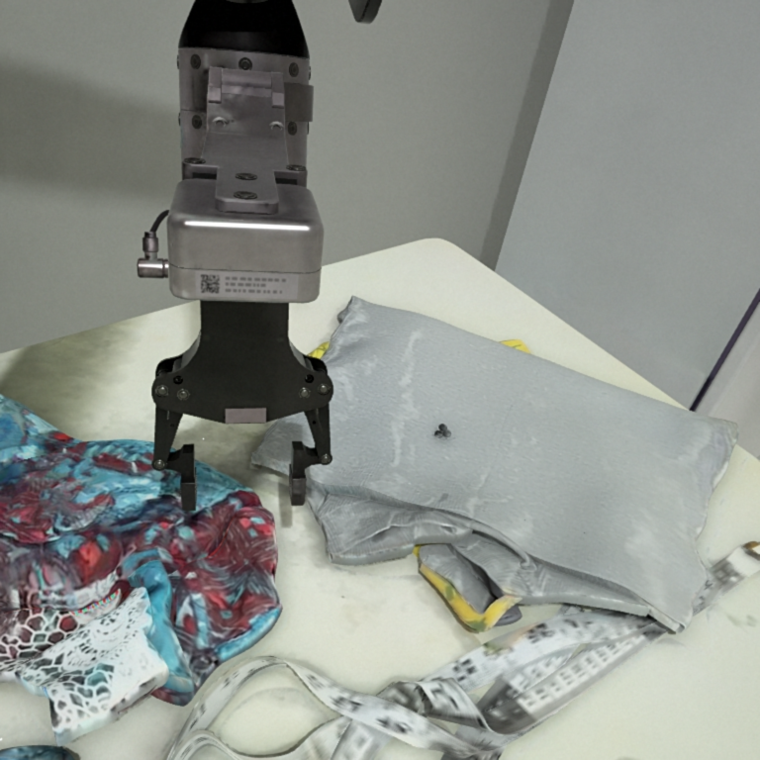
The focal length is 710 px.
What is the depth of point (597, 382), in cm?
60.9
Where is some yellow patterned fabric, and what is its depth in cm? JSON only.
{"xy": [498, 610], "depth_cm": 41.9}
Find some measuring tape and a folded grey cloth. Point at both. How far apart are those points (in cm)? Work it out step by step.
Measuring tape: at (500, 718), depth ~ 38.0 cm
Folded grey cloth: at (569, 503), depth ~ 49.7 cm
Offset in the image plane ~ 11.7 cm
Depth offset = 49.7 - 38.0 = 11.7 cm
Distance = sqrt(offset in the image plane**2 + depth offset**2) = sqrt(11.7**2 + 11.7**2) = 16.5 cm
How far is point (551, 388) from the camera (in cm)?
59.8
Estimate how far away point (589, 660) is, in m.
0.42
